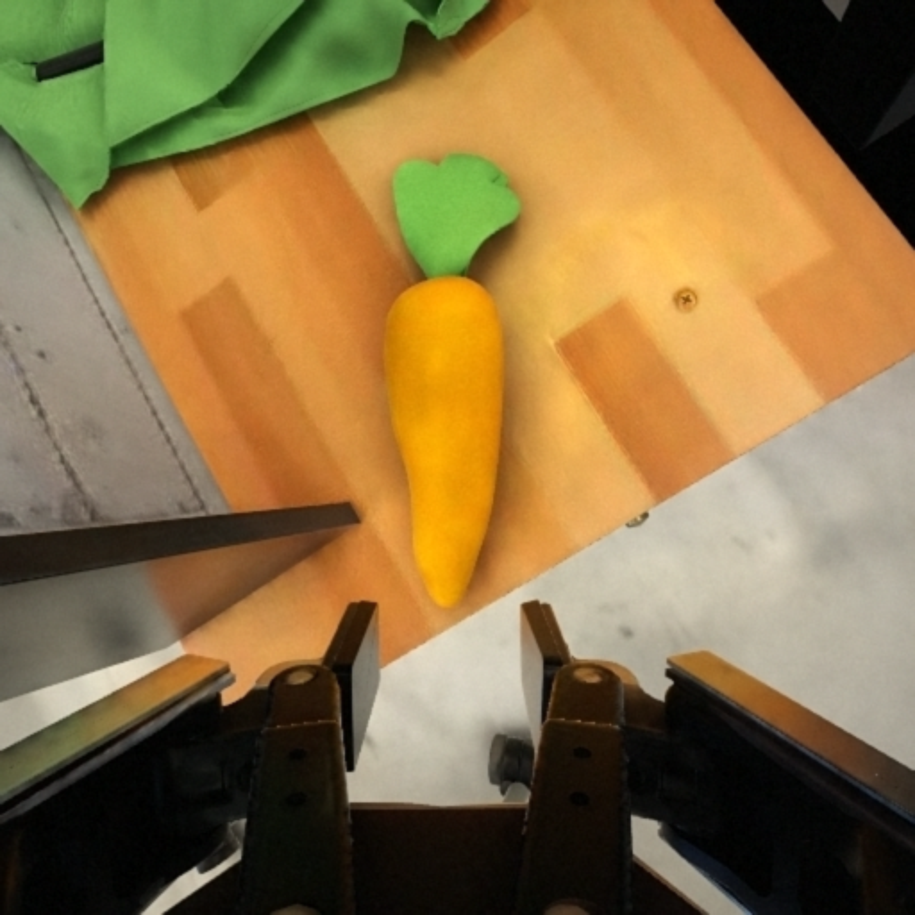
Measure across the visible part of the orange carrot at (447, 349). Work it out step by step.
Physical size ≈ 15.6 cm
Opposite edges: (433, 600), (458, 153)
Size in pixels = √((458 - 433)² + (600 - 153)²) = 448 px
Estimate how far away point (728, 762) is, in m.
0.104
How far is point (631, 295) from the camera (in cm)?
22.0
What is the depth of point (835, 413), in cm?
71.2
